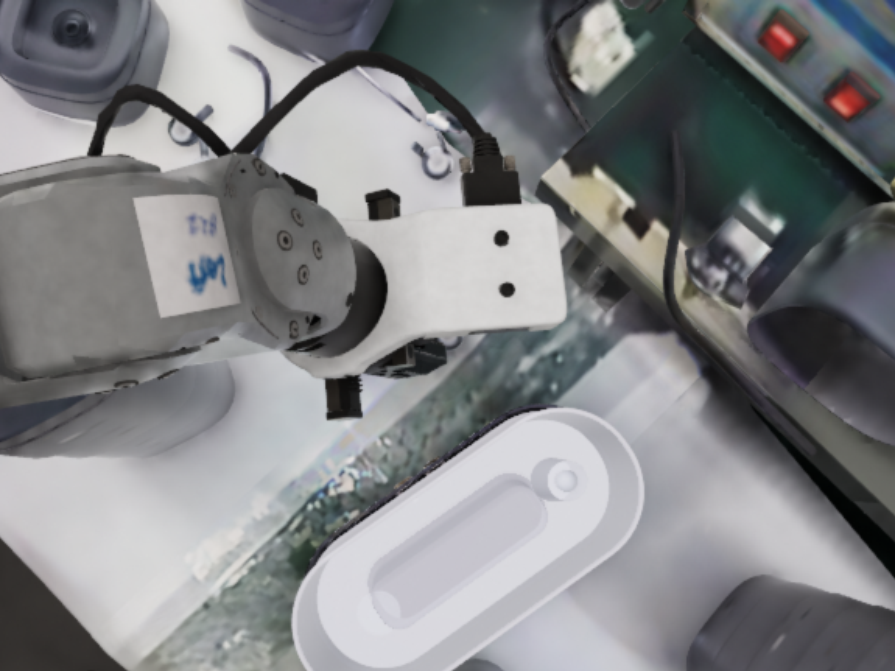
[request] The white oval tank is how far from the camera?
[reply] Approximately 38 centimeters.
[request] Longest side of the white oval tank — how long?
[reply] Approximately 17 centimeters.
